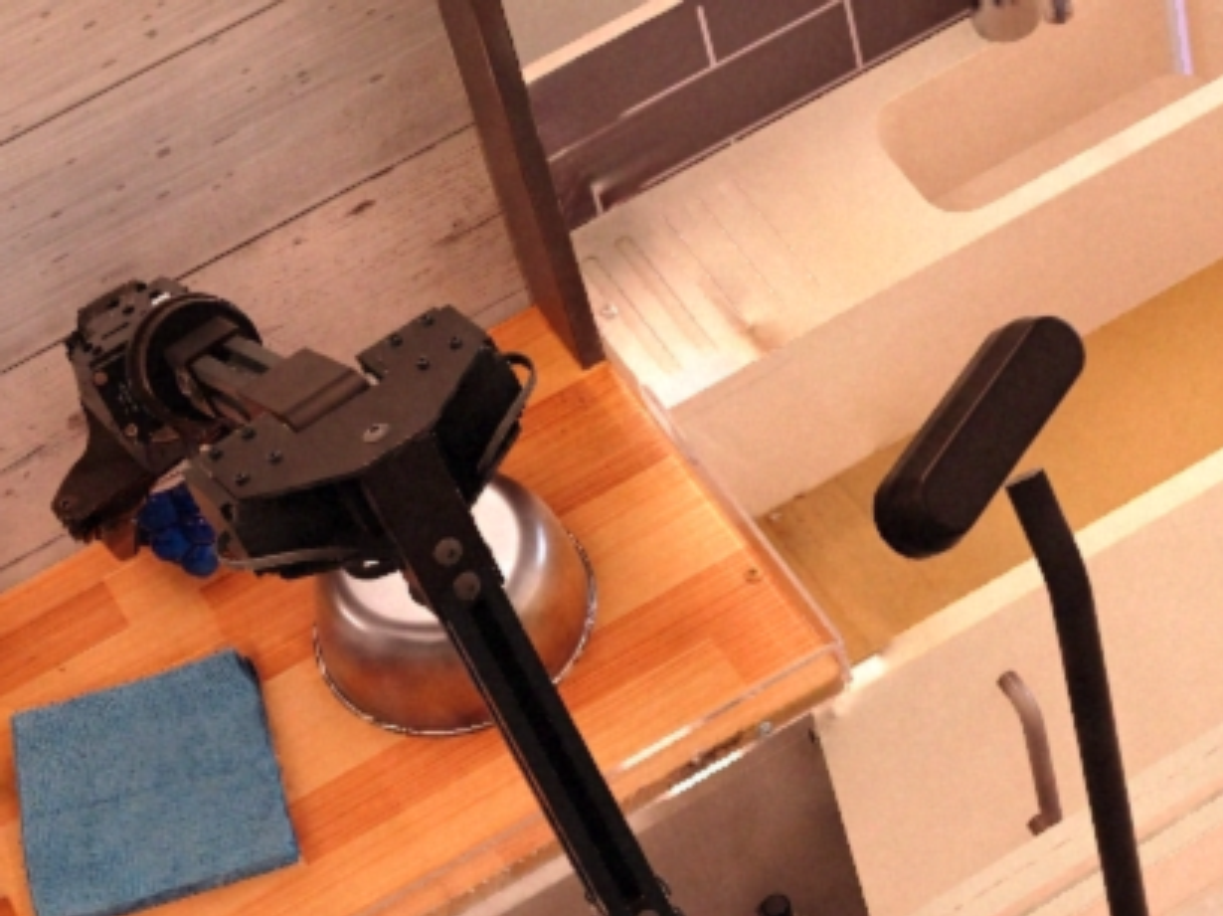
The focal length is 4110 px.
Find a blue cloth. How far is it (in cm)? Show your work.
Pixel: (123, 824)
Edges: (21, 830), (274, 751)
Size in the image = √((274 − 21)² + (830 − 751)²) = 265 px
Real size ≈ 10.6 cm
Depth = focal length × real size / size in the image = 4110 × 10.6 / 265 = 164.4 cm
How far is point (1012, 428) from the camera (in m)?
1.251
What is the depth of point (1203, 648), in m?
1.871
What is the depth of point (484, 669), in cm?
129.5
